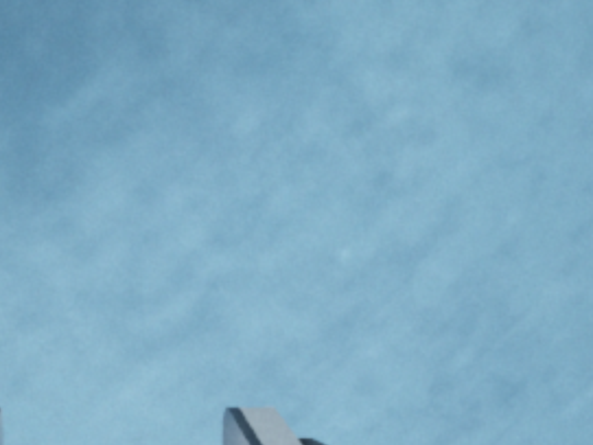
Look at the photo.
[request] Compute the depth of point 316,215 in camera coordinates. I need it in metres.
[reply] 0.252 meters
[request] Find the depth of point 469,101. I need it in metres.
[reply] 0.253 meters
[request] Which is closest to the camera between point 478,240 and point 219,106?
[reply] Point 219,106
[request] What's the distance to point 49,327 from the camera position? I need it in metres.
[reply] 0.239 meters
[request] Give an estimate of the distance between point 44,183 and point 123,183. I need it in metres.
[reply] 0.017 meters
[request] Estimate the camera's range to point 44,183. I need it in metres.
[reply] 0.224 meters
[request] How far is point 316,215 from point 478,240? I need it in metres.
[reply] 0.042 meters
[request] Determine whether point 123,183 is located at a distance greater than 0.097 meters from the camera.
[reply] Yes
